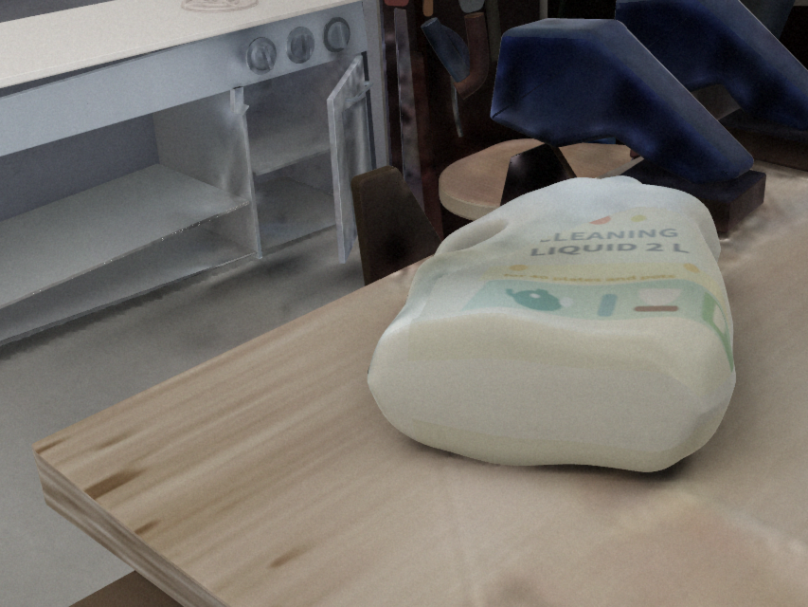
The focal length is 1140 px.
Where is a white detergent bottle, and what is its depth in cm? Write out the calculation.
Location: (498, 370)
Edges: (399, 312), (733, 328)
Size in pixels = sqrt((733 - 399)**2 + (328 - 312)**2) = 334 px
True size ~ 5.8 cm
Distance = focal length * true size / size in pixels = 1140 * 5.8 / 334 = 19.8 cm
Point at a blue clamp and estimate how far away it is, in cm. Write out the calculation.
Location: (536, 71)
Edges: (491, 105), (731, 133)
Size in pixels = sqrt((731 - 491)**2 + (133 - 105)**2) = 242 px
True size ~ 6.5 cm
Distance = focal length * true size / size in pixels = 1140 * 6.5 / 242 = 30.6 cm
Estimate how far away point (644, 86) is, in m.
0.286
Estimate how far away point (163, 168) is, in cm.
200.1
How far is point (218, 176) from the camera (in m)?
1.908
